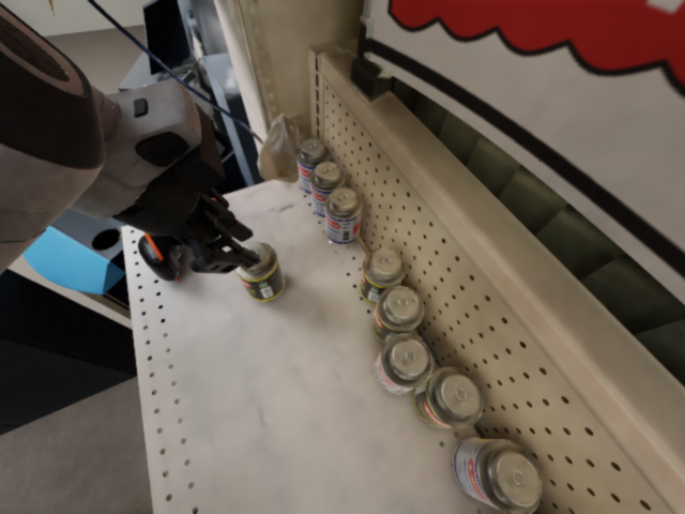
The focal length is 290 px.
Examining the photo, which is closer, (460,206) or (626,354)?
(626,354)

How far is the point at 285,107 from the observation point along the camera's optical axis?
22.43 inches

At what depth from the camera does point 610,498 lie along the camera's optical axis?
0.23 metres

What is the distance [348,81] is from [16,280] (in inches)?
50.03

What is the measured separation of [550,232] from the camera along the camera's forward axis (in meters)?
0.37

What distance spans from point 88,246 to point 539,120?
1.22 metres

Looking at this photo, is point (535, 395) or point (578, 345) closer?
point (578, 345)

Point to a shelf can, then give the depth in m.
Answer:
(497, 472), 0.284 m

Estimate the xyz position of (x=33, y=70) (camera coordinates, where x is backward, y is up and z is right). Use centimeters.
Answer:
(-11.4, 7.3, -12.1)

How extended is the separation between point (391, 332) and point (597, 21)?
0.35 meters

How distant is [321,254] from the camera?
0.53 metres

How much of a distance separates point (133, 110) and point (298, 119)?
0.43 meters

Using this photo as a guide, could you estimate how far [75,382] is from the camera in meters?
1.23

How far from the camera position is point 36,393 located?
1161 millimetres

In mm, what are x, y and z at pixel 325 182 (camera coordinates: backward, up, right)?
(-502, 131, -28)

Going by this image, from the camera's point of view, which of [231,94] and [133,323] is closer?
[133,323]

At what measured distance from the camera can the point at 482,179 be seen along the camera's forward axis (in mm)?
450

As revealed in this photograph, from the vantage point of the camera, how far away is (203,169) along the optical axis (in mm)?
223
